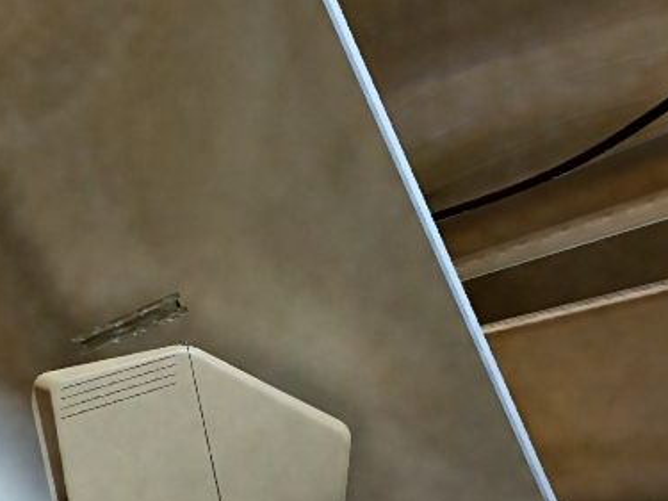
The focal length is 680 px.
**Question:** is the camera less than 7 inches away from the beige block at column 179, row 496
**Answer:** yes

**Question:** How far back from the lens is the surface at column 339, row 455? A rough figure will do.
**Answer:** 4 inches

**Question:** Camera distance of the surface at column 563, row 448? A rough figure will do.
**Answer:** 13 inches

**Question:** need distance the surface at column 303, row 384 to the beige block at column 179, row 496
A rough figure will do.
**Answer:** 2 inches

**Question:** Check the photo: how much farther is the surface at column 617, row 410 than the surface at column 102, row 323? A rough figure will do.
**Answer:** 7 inches

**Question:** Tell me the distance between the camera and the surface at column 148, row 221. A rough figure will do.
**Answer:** 5 inches

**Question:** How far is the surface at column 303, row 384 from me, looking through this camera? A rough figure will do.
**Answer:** 5 inches

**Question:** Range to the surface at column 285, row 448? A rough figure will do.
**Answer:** 4 inches

